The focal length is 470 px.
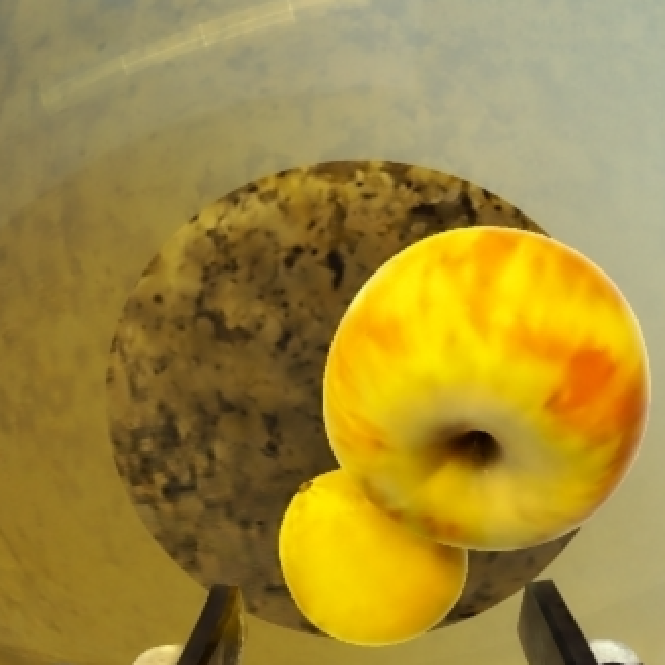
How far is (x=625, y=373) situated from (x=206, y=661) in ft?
0.352

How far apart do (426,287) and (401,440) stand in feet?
0.103

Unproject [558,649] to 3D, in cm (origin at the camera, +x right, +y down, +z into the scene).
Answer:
(4.9, 7.5, 8.3)

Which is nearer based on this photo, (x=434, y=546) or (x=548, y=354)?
(x=548, y=354)

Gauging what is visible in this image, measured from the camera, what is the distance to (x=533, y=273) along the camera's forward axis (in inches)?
3.25

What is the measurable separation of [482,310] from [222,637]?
9.6cm

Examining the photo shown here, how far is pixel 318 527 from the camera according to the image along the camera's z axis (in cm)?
12.3

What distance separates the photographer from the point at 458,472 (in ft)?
0.319

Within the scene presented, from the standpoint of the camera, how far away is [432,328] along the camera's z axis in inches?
3.34

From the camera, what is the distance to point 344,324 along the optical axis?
4.19 inches

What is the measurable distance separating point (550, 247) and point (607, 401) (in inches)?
1.35

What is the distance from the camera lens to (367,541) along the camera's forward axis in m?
0.117

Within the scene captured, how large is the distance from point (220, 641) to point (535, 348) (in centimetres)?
9.6

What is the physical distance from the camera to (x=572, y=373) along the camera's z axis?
0.076 metres

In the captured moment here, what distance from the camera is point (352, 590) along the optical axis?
11.4 centimetres

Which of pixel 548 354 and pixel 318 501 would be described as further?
pixel 318 501

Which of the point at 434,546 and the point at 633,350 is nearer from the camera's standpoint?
the point at 633,350

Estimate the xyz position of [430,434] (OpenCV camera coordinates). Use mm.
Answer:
(19, 21, 92)

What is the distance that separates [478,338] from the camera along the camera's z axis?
3.18 inches

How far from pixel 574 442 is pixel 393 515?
1.85 inches

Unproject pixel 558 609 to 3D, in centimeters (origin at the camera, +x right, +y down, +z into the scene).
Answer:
(5.5, 7.2, 9.6)
